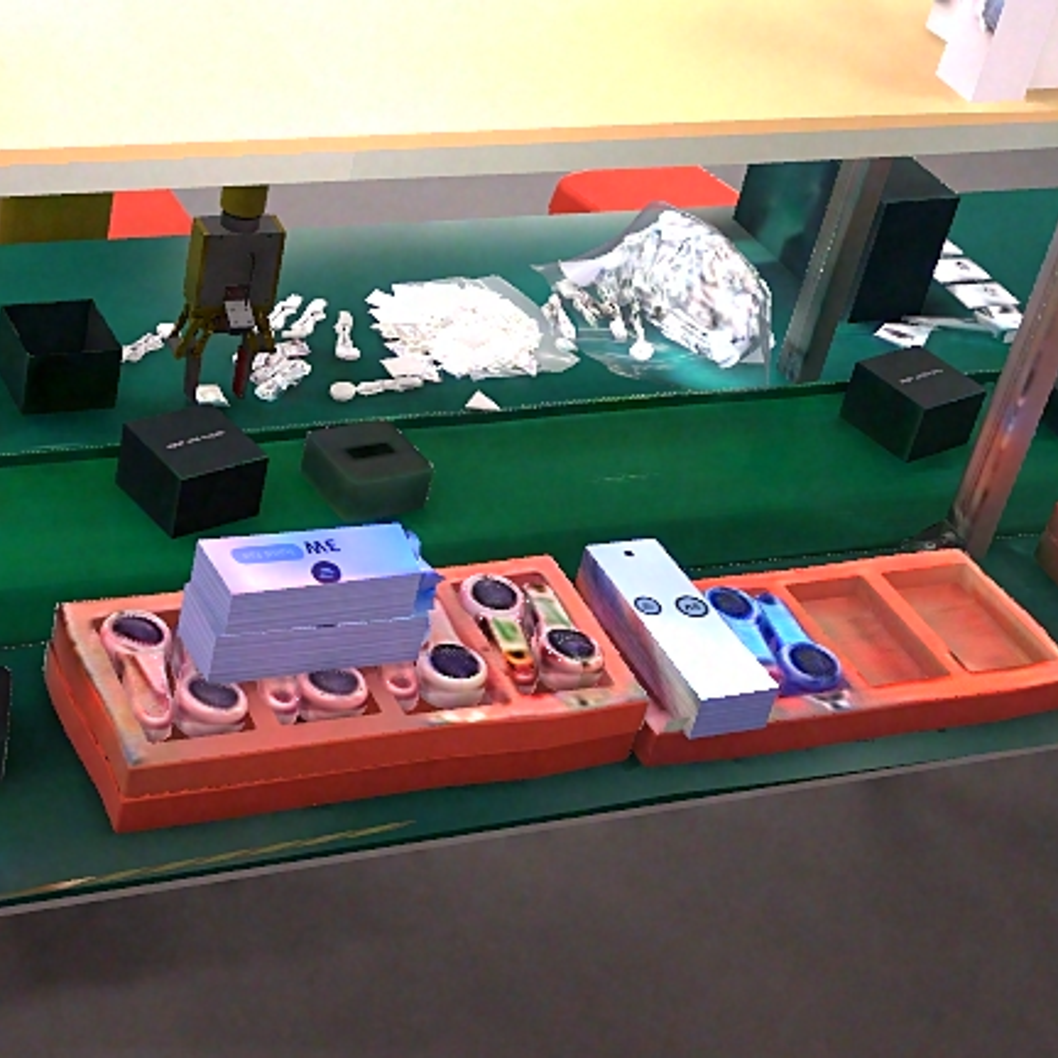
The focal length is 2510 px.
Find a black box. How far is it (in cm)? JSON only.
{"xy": [216, 481], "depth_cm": 254.4}
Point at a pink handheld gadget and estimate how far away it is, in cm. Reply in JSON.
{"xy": [138, 645], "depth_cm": 226.1}
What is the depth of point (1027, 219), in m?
3.449
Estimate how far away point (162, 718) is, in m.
2.192
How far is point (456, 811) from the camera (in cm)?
227.3
